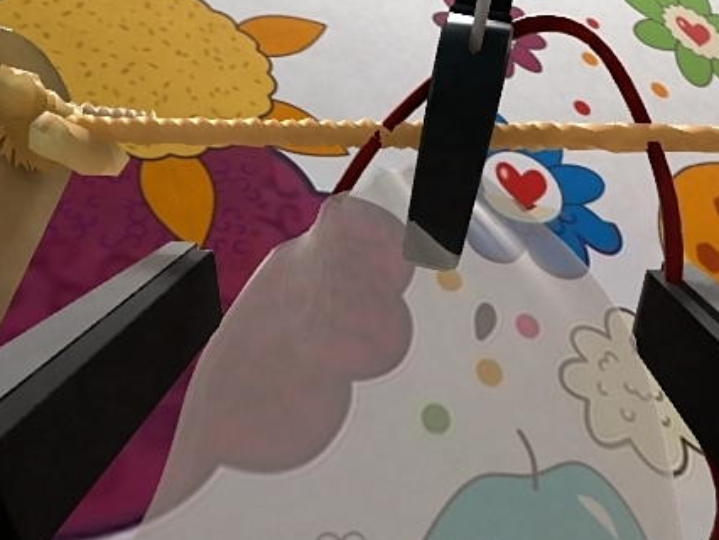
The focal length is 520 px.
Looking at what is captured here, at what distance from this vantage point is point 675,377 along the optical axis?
0.201 ft

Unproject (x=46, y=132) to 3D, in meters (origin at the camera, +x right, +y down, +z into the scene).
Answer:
(-0.043, -0.019, 0.079)

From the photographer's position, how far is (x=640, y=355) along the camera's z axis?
7.2cm

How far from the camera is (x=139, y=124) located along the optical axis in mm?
83

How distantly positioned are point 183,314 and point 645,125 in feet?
0.225

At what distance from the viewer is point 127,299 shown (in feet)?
0.209

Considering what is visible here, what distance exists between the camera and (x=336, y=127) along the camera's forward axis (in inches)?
3.08

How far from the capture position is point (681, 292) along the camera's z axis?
6.5 cm

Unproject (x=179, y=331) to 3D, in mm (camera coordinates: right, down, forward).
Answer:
(-23, 9, 70)

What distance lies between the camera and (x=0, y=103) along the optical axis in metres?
0.081

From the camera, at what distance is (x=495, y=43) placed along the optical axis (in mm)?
62

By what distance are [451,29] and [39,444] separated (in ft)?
0.195

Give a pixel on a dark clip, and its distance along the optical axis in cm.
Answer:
(461, 100), 6.2 cm

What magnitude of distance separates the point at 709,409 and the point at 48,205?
0.332 feet

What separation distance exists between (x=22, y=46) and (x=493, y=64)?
72 mm
